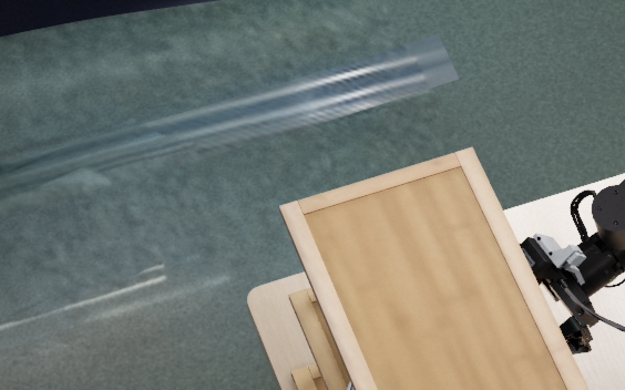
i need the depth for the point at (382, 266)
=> 2.75 meters
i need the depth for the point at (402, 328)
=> 2.70 meters
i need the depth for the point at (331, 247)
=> 2.77 meters
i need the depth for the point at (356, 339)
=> 2.70 meters
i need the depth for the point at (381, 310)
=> 2.72 meters
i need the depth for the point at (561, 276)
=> 2.81 meters
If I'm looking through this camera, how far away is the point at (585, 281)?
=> 2.87 meters
